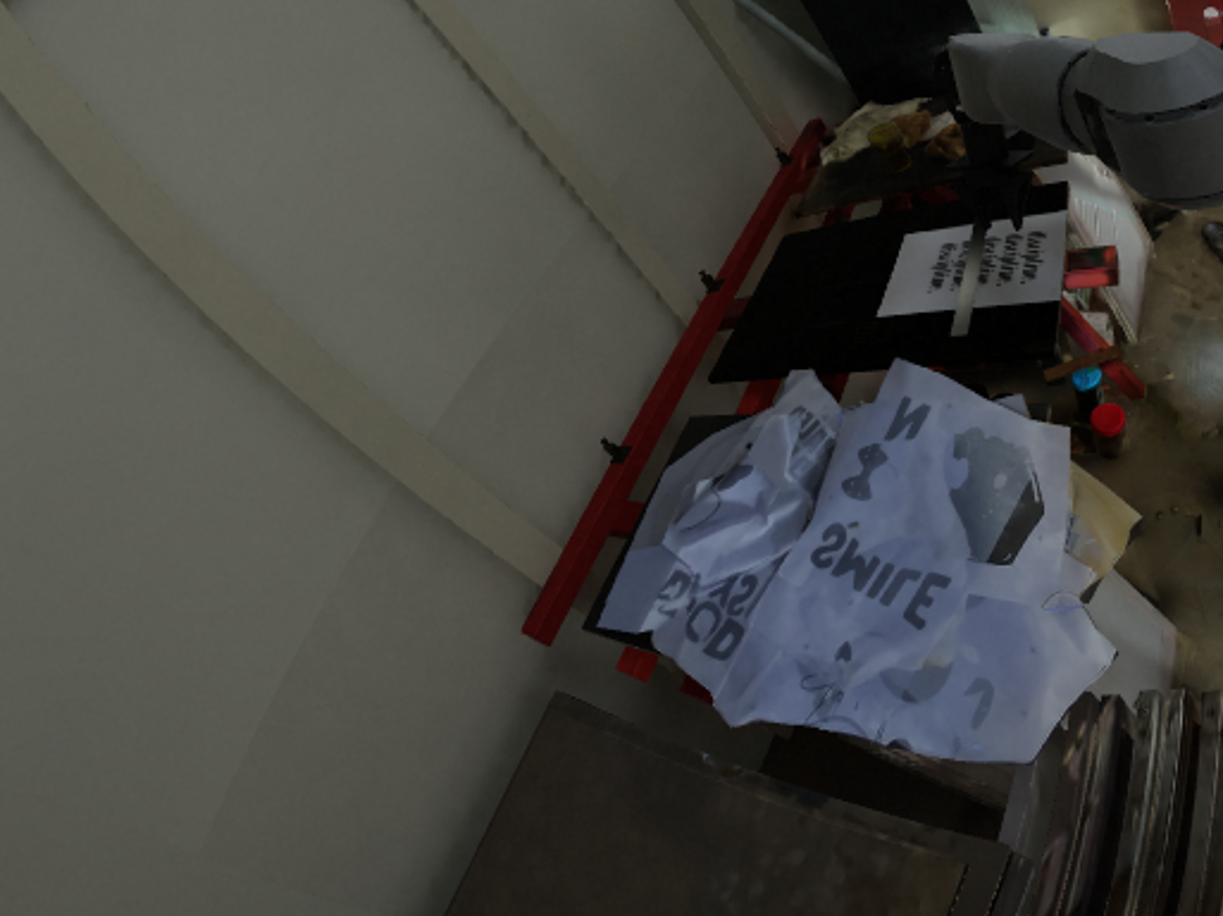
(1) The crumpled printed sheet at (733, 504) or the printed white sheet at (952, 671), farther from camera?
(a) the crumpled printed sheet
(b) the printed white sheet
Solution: (a) the crumpled printed sheet
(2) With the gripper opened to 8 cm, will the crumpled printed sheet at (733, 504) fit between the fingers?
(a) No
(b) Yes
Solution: (a) No
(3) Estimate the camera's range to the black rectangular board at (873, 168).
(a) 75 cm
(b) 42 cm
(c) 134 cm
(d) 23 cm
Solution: (c) 134 cm
